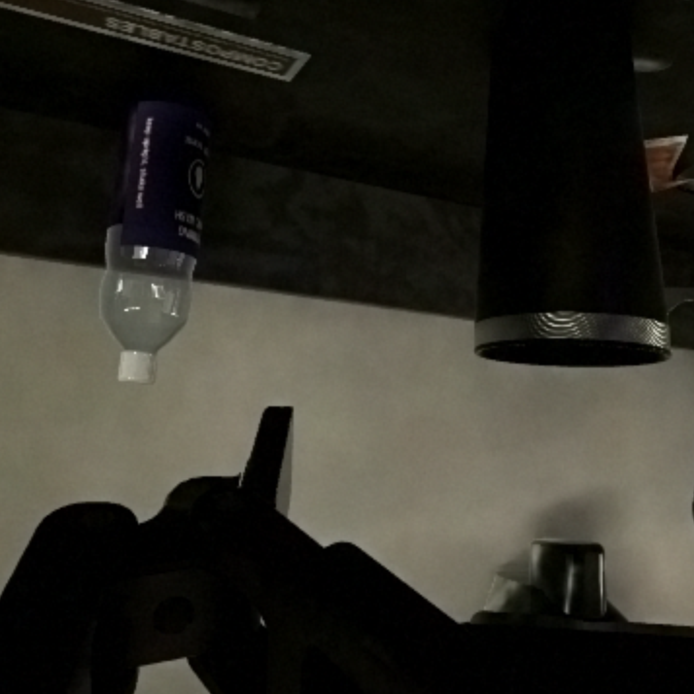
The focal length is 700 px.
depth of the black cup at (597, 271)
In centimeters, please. Looks like 29.7 centimeters.
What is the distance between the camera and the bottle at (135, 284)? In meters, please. That's 0.410 meters.
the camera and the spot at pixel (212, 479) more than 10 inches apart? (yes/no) No.
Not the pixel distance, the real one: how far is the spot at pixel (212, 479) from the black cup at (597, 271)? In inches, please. Best guess: 8.7 inches.
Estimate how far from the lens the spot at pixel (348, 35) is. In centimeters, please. Around 35.2 centimeters.
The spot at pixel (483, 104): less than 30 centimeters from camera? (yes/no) No.
